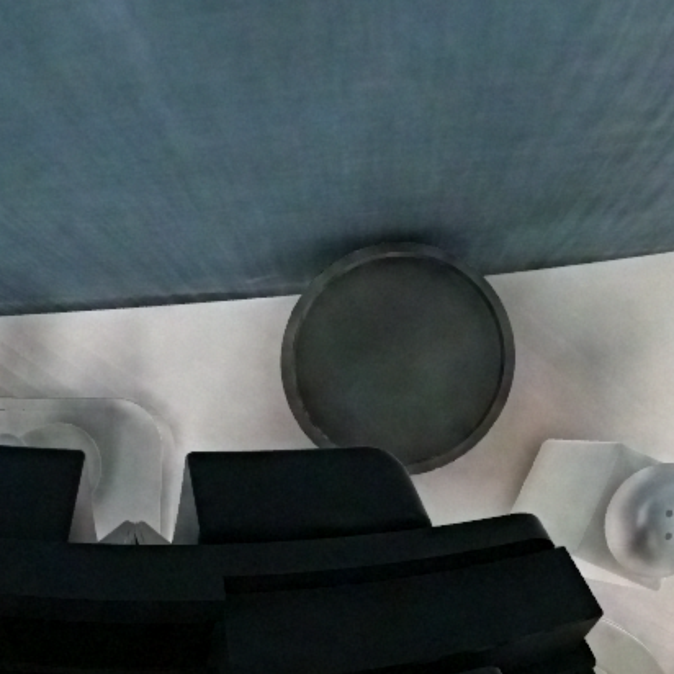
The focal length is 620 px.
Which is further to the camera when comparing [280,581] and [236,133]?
[236,133]

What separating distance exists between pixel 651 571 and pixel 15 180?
0.529 ft

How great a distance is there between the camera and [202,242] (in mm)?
166

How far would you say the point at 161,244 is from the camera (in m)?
0.17

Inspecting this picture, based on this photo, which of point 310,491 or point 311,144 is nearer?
point 310,491

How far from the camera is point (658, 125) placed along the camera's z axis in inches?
4.75

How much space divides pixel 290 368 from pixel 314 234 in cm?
3.6

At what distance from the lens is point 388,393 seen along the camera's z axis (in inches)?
6.51

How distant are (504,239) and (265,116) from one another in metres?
0.10

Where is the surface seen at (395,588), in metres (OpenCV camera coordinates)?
(0.005, 0.019, 0.044)

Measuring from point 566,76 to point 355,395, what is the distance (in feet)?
0.31

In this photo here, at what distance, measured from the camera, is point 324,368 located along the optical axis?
6.59 inches

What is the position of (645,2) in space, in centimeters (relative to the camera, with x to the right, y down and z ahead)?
(5.3, -4.9, 8.2)

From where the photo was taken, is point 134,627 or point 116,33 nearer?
point 134,627

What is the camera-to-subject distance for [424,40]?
3.53 inches

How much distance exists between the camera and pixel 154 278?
195 millimetres

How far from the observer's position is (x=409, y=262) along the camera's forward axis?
173mm
